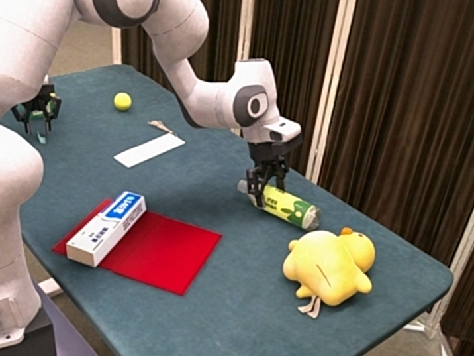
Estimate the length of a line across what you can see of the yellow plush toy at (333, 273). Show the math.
Actual size ≈ 14.6 cm
Endpoints: (315, 232), (345, 298)
Size in the image = √((345 − 315)² + (298 − 232)²) = 72 px
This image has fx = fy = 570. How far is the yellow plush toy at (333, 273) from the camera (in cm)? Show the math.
Depth = focal length × actual size ÷ size in the image = 570 × 14.6 ÷ 72 = 115.6 cm
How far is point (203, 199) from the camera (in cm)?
141.7
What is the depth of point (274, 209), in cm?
135.9
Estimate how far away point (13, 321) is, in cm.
99.4
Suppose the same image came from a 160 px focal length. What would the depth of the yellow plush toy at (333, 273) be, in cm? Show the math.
Depth = focal length × actual size ÷ size in the image = 160 × 14.6 ÷ 72 = 32.4 cm
